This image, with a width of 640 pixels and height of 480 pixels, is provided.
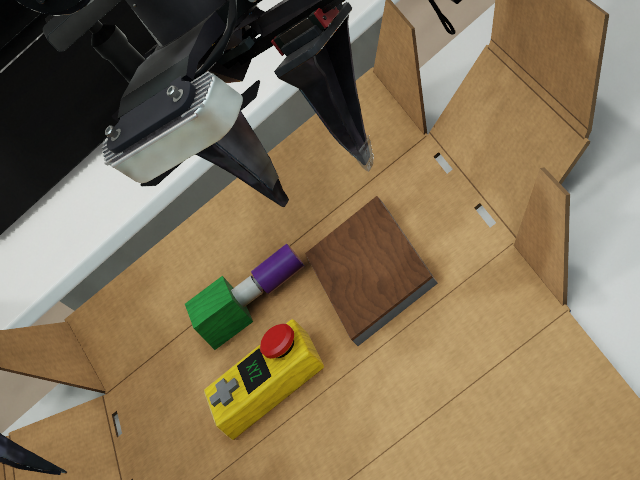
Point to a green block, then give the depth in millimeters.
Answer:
(217, 312), 801 millimeters

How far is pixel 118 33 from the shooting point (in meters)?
1.10

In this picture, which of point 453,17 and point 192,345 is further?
point 453,17

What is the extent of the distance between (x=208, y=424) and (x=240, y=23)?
25.8 cm

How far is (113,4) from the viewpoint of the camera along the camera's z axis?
3.468ft

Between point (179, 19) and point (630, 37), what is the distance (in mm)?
292

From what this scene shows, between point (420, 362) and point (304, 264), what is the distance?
0.15 metres

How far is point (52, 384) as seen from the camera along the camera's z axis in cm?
241.2

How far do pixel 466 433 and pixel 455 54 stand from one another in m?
0.33

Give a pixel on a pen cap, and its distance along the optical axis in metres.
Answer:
(289,264), 0.807 metres

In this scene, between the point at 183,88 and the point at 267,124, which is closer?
the point at 183,88

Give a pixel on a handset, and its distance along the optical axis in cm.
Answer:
(275, 369), 73.7 cm

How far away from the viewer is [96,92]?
1.19 metres

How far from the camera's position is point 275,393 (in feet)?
2.42

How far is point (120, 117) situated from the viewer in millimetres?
627

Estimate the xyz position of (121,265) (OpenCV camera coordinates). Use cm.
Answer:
(-19.1, 2.5, 120.8)

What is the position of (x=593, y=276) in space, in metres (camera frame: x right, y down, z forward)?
(0.145, 0.019, 0.663)

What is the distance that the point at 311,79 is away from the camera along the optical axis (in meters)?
0.65

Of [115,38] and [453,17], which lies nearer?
[115,38]

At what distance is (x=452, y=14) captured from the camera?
240.1cm
